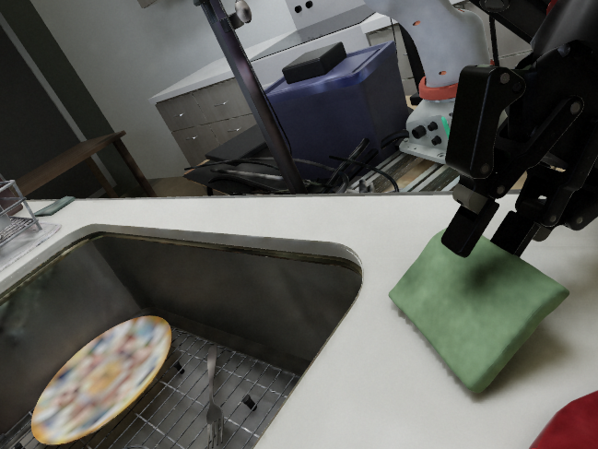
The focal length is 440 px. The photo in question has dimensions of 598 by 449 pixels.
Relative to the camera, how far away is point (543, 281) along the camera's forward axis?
24.7 cm

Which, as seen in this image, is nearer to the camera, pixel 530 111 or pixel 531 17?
pixel 530 111

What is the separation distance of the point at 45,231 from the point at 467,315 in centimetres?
97.0

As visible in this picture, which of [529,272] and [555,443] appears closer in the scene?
[555,443]

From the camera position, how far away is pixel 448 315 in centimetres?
28.6

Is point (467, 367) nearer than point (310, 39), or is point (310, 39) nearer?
point (467, 367)

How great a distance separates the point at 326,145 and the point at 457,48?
1.188ft

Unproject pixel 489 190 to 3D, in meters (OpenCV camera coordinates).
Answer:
(0.108, -0.019, 0.252)

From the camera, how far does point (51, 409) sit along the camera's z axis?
0.777 m

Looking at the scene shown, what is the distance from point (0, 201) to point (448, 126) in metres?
1.268

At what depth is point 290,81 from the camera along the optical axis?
1.021 m

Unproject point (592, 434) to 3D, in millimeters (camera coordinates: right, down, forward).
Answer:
(128, 91, 199)

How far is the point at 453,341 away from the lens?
10.76 inches

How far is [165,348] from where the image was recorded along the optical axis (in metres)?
0.780

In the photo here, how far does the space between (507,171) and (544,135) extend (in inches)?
1.03

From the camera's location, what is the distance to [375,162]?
97.2cm

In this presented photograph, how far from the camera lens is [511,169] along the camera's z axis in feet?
0.814

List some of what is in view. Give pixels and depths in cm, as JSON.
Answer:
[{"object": "painted plate", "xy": [129, 365], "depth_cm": 80.0}, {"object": "green sponge", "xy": [476, 322], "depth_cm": 26.7}, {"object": "dish rack", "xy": [8, 183], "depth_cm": 93.9}, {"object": "sink rack", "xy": [181, 371], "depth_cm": 76.8}, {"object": "fork", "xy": [215, 413], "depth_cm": 62.2}]
